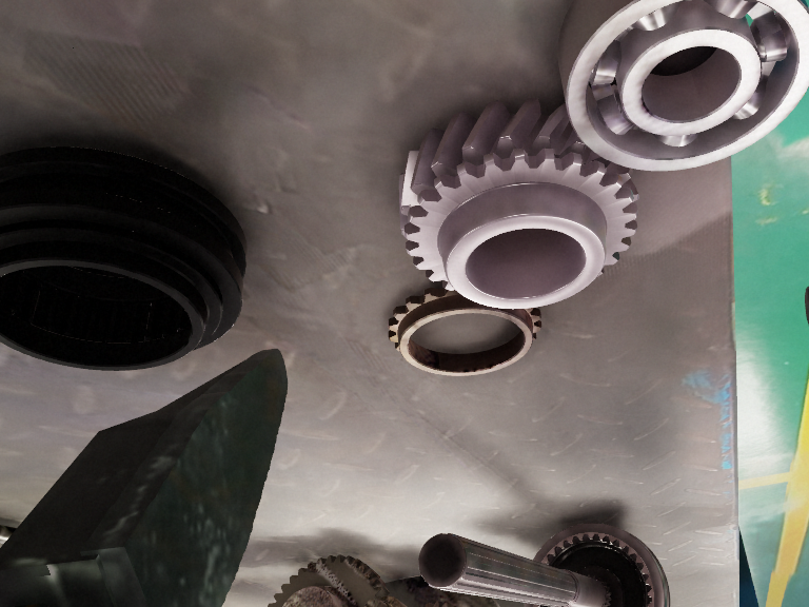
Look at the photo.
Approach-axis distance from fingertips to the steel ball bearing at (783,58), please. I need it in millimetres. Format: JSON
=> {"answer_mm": 40}
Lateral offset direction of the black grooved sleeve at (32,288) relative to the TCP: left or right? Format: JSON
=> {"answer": "left"}
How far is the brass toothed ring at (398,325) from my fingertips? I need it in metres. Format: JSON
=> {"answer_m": 0.123}
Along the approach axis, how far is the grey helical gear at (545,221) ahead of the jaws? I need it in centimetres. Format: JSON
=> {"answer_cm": 4.4}
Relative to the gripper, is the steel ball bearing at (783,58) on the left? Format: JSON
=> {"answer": false}
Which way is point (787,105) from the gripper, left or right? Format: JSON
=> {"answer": "right"}
